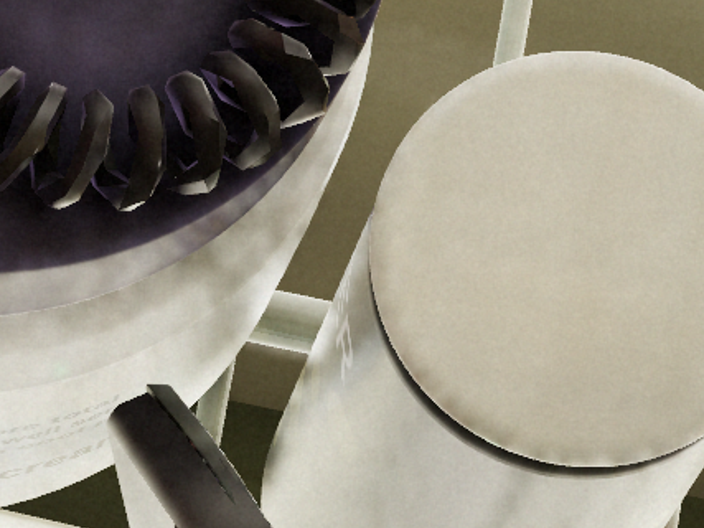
Measured from the camera, the spot at pixel (571, 518) is 64.9 centimetres away.
Relative to the camera, the spot at pixel (544, 25) is deeper than the spot at pixel (251, 187) by 82.5 centimetres.
From the lens, the spot at pixel (647, 294) is about 63.6 centimetres away.
A straight line from the spot at pixel (544, 25) to the spot at pixel (642, 251) would be 83.5 centimetres long.
